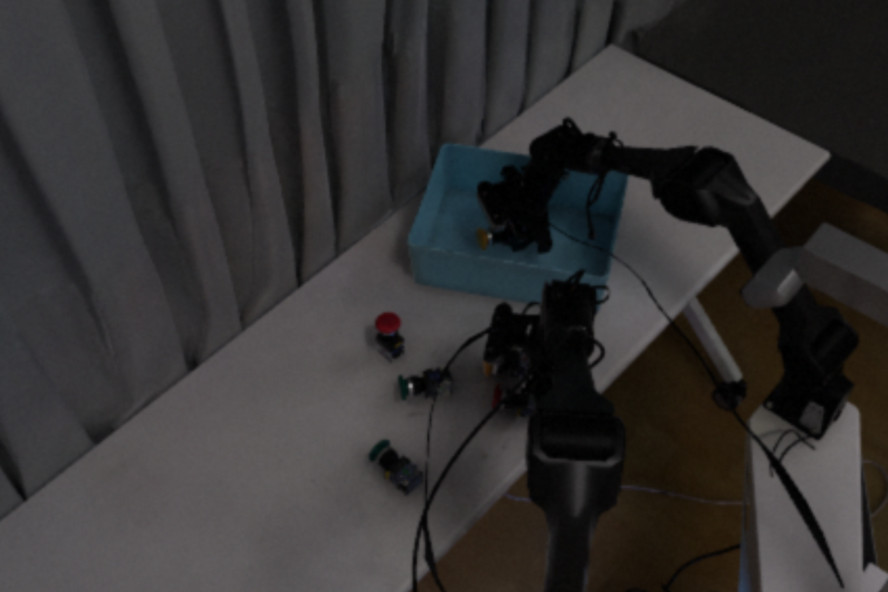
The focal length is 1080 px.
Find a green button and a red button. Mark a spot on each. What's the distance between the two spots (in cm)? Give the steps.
Green button: at (407, 478), depth ≈ 147.4 cm
Red button: at (388, 322), depth ≈ 159.0 cm
Gap in the image plane ≈ 21.2 cm
Depth gap = 159.0 - 147.4 = 11.6 cm
Total distance = √(gap in the image plane² + depth gap²) = √(21.2² + 11.6²) = 24.2 cm
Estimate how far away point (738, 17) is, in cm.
218.6
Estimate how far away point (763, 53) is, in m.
2.11
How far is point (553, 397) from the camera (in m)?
1.11
